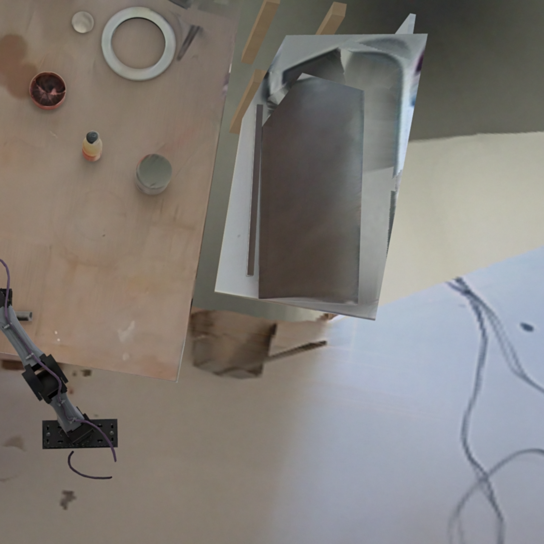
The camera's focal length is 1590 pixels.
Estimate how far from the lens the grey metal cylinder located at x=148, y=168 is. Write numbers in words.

fifteen feet

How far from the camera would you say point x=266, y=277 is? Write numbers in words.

fifteen feet

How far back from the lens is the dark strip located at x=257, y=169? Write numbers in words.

fifteen feet

